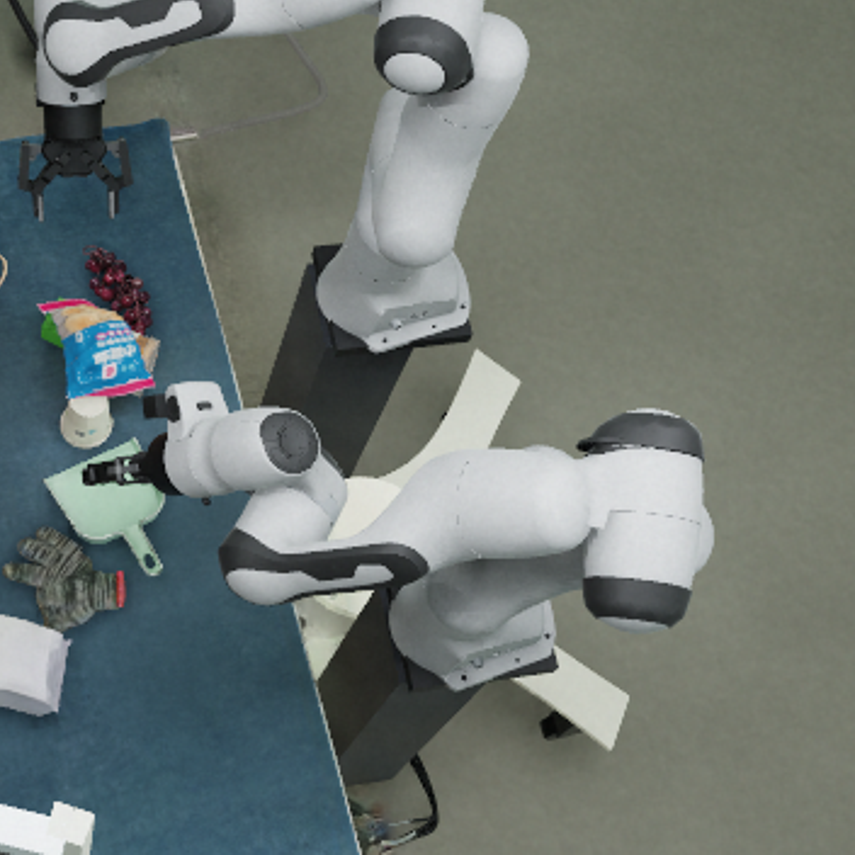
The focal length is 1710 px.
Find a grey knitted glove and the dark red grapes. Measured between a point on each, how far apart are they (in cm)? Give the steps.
Grey knitted glove: at (57, 584), depth: about 227.9 cm
Dark red grapes: at (132, 295), depth: about 244.5 cm
Offset in the image plane: about 40.8 cm
Depth offset = 244.5 - 227.9 = 16.6 cm
Total distance = sqrt(offset in the image plane^2 + depth offset^2) = sqrt(40.8^2 + 16.6^2) = 44.0 cm
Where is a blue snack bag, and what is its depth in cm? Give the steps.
Location: (81, 321)
Opposite edges: (63, 356), (131, 332)
Span in the image = sqrt((131 - 63)^2 + (356 - 332)^2) = 72 px
Physical span: about 9.7 cm
Distance = focal length * physical span / span in the image = 1710 * 9.7 / 72 = 230.4 cm
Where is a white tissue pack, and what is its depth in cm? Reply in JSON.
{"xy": [1, 654], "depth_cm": 214.3}
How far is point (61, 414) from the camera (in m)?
2.396
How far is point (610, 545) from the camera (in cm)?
164.6
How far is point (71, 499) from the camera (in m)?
2.344
